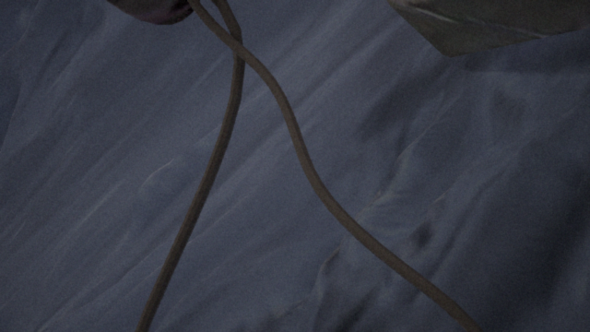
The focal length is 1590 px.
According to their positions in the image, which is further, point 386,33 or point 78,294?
point 78,294

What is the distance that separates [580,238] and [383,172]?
11.5cm

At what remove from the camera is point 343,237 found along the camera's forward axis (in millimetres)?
546

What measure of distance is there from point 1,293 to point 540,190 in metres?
0.462

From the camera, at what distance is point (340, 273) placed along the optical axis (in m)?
0.515

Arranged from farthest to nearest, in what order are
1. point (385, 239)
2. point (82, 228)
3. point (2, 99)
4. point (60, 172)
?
point (2, 99) > point (60, 172) > point (82, 228) > point (385, 239)

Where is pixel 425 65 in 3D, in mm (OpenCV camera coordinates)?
(47, -36, 571)

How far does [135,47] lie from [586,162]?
0.560 metres

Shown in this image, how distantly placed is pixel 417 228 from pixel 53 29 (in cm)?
65.7

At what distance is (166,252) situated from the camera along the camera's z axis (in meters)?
0.647

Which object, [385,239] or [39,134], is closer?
[385,239]

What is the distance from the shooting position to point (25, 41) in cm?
112.8

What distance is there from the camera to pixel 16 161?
1.048 meters

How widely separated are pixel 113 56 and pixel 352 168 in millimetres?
456

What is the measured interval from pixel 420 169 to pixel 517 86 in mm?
42

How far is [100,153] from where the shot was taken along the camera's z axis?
91.5 centimetres

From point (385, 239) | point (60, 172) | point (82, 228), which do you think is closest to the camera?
point (385, 239)

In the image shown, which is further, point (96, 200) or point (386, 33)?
point (96, 200)

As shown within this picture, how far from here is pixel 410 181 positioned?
0.520 meters

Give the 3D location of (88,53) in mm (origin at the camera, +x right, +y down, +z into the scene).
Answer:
(-137, -74, 1055)

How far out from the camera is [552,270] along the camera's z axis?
1.507ft

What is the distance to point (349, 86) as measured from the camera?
627 millimetres

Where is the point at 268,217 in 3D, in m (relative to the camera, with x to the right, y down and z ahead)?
(-0.010, 0.019, 0.595)
